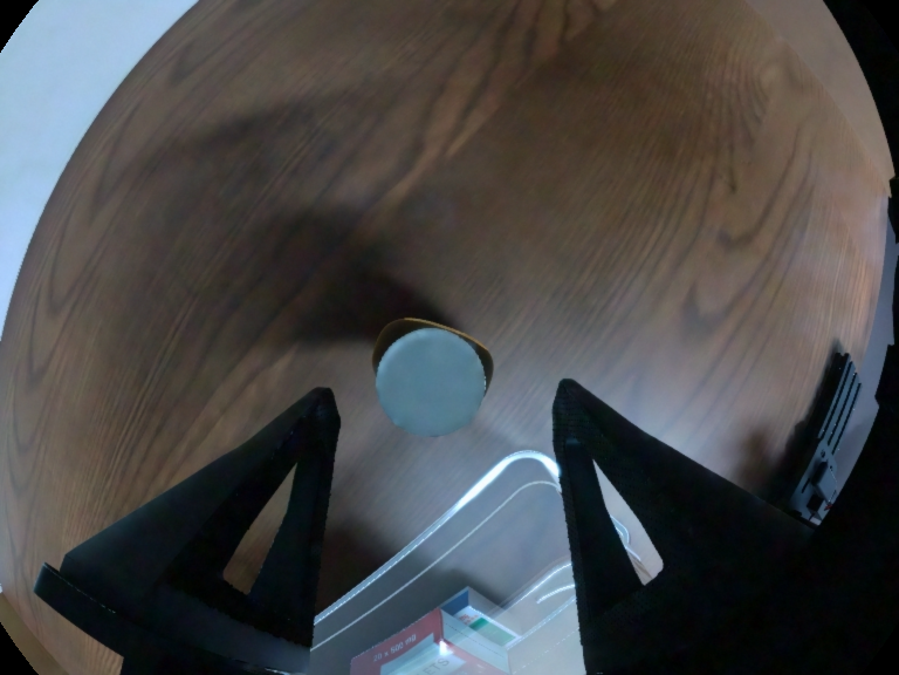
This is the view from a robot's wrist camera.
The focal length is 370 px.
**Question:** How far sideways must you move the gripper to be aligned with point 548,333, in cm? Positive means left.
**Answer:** -6.3

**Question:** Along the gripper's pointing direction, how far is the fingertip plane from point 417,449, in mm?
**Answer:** 63

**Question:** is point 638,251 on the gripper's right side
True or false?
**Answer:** True

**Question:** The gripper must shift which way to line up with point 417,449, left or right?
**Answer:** left

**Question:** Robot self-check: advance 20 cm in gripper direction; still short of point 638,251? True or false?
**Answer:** False

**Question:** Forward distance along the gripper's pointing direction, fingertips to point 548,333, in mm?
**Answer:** 102

